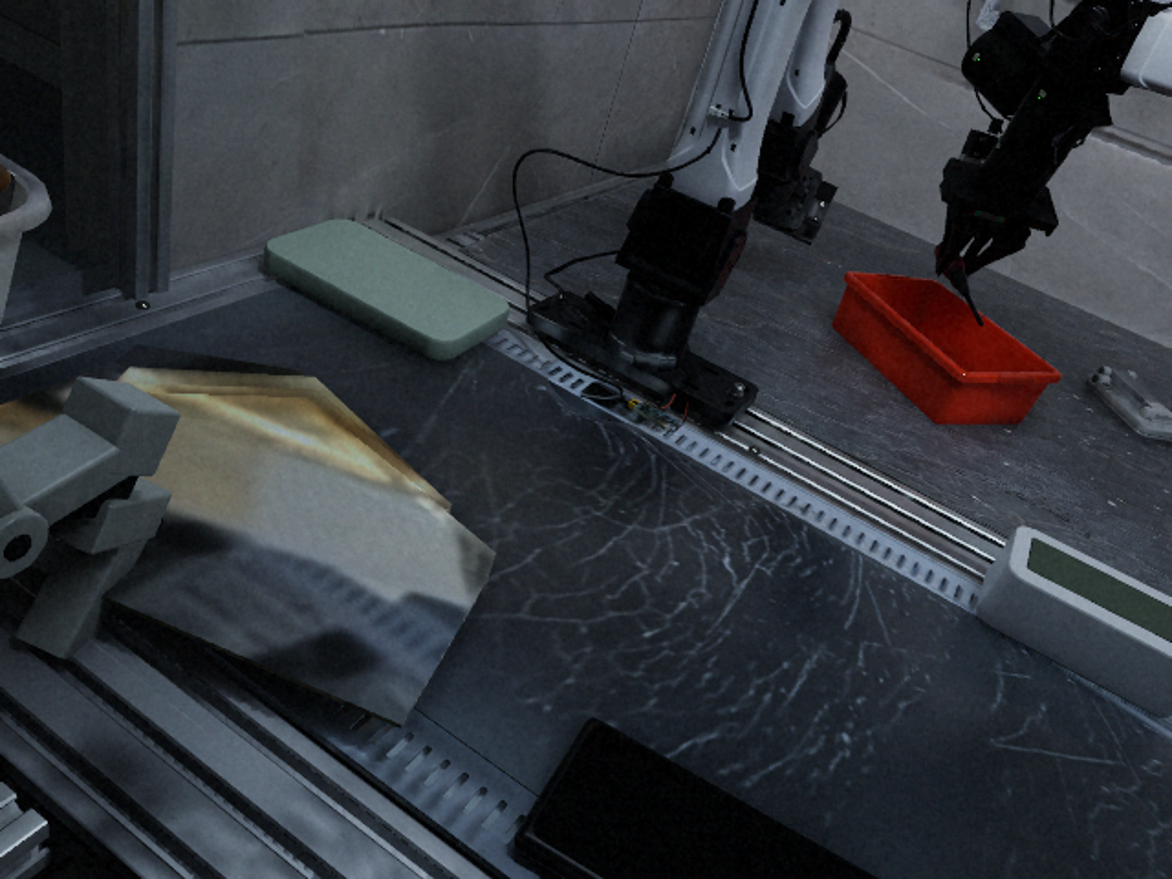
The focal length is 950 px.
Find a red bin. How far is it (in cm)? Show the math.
Pixel: (947, 381)
Opposite edges: (846, 283), (1024, 417)
Span in the image = sqrt((1024 - 846)**2 + (417 - 283)**2) = 223 px
True span ~ 21.9 cm
Depth = focal length * true span / span in the image = 950 * 21.9 / 223 = 93.3 cm
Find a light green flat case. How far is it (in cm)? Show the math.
Pixel: (462, 312)
Opposite edges: (283, 234), (485, 338)
Span in the image = sqrt((485 - 283)**2 + (338 - 234)**2) = 227 px
True span ~ 19.2 cm
Depth = focal length * true span / span in the image = 950 * 19.2 / 227 = 80.4 cm
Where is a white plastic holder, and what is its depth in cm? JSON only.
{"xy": [1138, 412], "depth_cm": 101.7}
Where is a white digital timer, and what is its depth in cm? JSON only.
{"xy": [1075, 586], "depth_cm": 62.5}
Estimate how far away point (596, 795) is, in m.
0.437
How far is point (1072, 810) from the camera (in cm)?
52.8
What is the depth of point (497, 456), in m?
0.654
